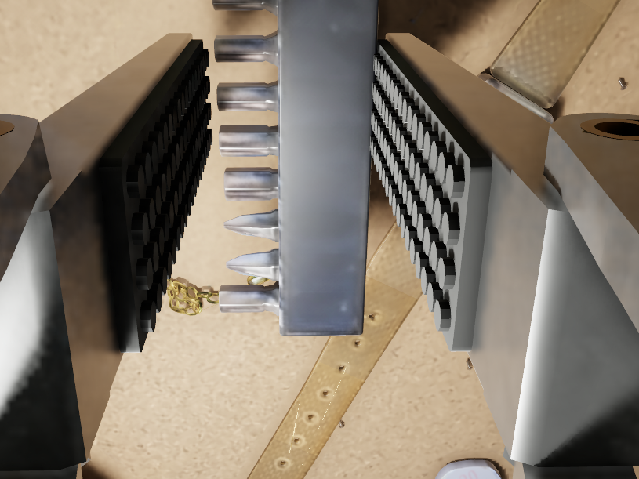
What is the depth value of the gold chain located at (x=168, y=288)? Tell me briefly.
Roughly 183 mm.

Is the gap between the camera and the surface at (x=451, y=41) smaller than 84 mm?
no

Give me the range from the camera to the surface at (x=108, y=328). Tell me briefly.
Approximately 66 mm.

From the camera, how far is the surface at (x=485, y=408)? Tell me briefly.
205 mm or so.

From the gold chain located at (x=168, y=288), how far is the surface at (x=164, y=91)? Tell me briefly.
Looks like 101 mm.

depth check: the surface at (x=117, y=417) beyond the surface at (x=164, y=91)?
yes

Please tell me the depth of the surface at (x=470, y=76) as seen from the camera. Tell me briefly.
95 mm.

